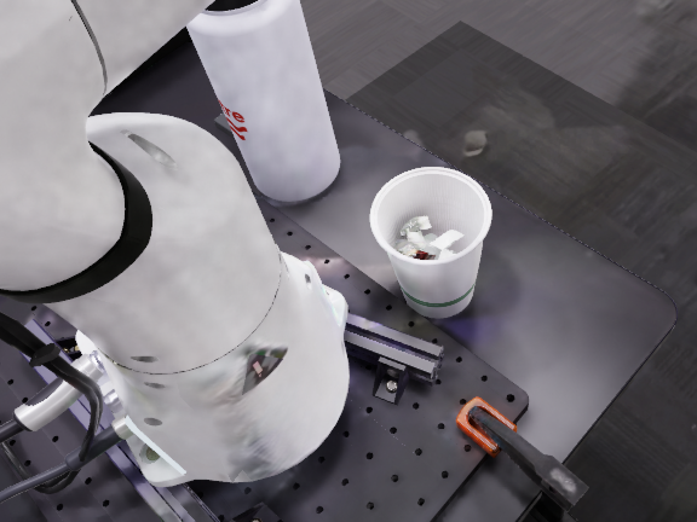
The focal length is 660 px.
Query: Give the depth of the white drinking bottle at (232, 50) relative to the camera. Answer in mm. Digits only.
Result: 505
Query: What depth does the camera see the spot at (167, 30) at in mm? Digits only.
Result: 237
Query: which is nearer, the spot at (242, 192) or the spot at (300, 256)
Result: spot at (242, 192)
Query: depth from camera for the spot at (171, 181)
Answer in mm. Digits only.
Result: 282
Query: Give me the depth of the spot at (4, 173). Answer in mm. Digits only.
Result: 199
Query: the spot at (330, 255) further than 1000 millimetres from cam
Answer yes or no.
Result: No.
